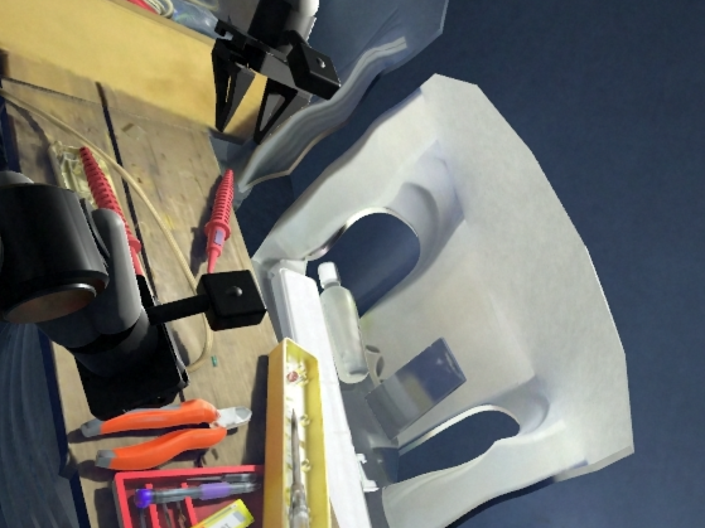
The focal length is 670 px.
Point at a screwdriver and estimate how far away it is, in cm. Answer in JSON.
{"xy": [298, 522], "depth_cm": 63.7}
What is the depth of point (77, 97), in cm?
81.9
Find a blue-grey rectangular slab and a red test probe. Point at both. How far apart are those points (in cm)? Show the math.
Blue-grey rectangular slab: pixel (423, 379), depth ≈ 93.1 cm
Red test probe: pixel (217, 237), depth ≈ 80.7 cm
Gap in the image plane ≈ 30.7 cm
Depth gap = 93.1 - 80.7 = 12.4 cm
Distance = √(gap in the image plane² + depth gap²) = √(30.7² + 12.4²) = 33.1 cm
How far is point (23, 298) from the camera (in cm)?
34.2
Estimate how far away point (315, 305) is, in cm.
94.6
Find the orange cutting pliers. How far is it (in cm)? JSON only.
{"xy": [125, 456], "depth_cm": 57.5}
